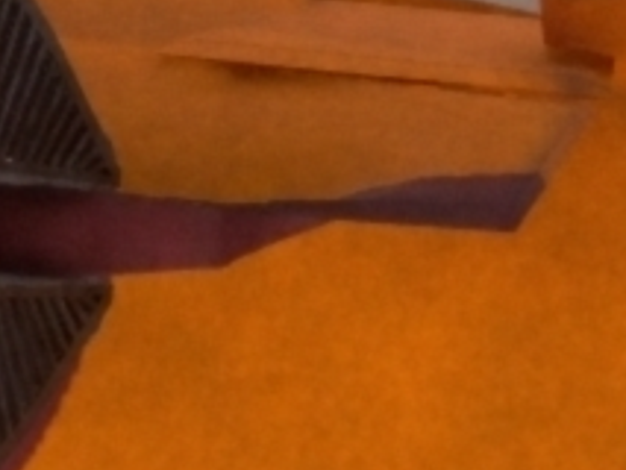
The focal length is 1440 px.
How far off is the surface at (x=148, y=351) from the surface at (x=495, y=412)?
About 8.1 cm apart.
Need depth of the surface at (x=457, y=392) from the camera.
Close to 32.3 cm.
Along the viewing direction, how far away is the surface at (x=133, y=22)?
Roughly 29.4 cm from the viewpoint.
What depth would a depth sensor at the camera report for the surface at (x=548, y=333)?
Maybe 31.9 cm.
